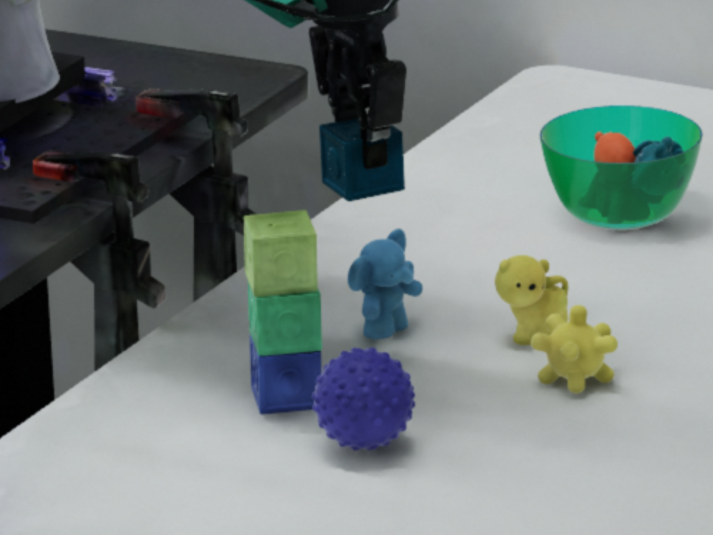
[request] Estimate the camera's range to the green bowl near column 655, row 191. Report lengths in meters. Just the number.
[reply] 3.88
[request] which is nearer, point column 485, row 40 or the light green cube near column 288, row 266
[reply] light green cube near column 288, row 266
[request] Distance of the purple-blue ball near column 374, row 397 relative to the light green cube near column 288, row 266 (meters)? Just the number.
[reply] 0.15
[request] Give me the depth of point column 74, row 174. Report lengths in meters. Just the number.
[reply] 3.73
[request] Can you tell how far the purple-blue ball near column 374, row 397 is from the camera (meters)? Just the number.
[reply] 3.45
